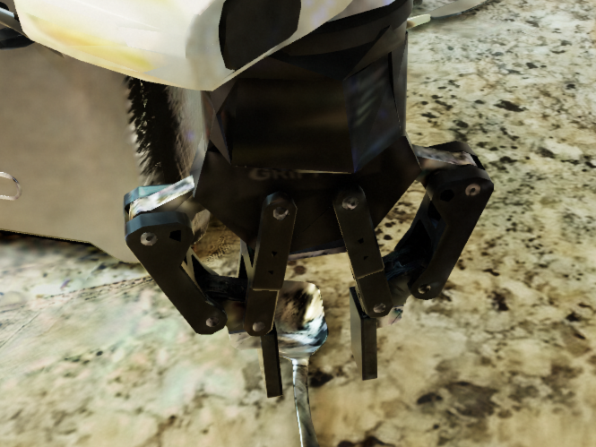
The scene depth at the dinner knife at (462, 7) is 0.770 m.
From the look of it, the surface at (0, 224) is 0.508 m from the camera.
The estimated distance from the surface at (481, 352) to the dinner knife at (462, 7) is 0.405 m.
The surface at (108, 118) is at a depth of 0.449 m.
Depth comparison of the surface at (480, 159) and the surface at (465, 381): the farther is the surface at (480, 159).
The segment joining the surface at (480, 159) and the surface at (465, 381) has a length of 0.196 m.
The surface at (73, 16) is at a depth of 0.237 m.
